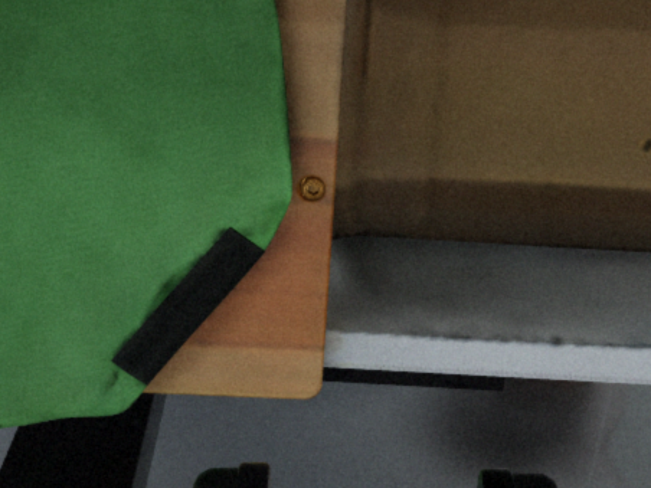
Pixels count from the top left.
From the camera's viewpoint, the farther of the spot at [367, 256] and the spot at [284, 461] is the spot at [284, 461].
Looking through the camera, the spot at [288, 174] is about 293 mm away.
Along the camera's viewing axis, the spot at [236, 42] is 280 mm out.
